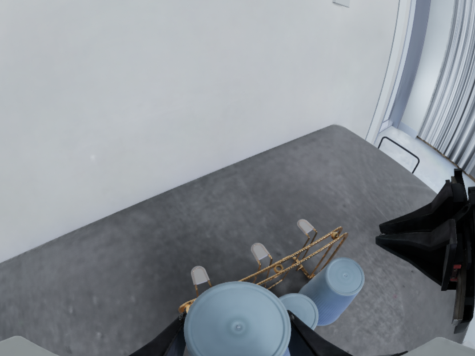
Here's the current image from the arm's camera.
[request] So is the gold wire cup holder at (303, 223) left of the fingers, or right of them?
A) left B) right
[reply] B) right
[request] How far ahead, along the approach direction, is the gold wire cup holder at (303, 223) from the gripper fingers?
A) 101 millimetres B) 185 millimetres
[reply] B) 185 millimetres
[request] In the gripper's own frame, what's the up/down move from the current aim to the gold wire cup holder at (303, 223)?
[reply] Up: 3 millimetres.
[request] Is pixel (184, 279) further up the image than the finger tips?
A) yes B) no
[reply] A) yes
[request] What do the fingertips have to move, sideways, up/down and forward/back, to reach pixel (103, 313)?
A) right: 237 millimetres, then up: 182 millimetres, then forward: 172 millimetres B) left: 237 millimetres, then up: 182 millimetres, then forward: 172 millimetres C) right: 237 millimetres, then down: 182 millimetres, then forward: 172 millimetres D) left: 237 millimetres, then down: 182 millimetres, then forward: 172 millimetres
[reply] D) left: 237 millimetres, then down: 182 millimetres, then forward: 172 millimetres
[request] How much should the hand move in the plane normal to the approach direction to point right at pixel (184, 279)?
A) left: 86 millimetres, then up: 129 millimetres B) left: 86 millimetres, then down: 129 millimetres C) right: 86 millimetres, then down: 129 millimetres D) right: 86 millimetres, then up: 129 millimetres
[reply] B) left: 86 millimetres, then down: 129 millimetres
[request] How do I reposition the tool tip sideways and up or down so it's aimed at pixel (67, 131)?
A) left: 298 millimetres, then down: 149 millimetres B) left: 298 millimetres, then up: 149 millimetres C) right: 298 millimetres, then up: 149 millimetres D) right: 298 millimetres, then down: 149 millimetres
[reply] B) left: 298 millimetres, then up: 149 millimetres
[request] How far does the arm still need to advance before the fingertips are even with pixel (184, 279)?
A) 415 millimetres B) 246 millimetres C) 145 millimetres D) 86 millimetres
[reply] B) 246 millimetres
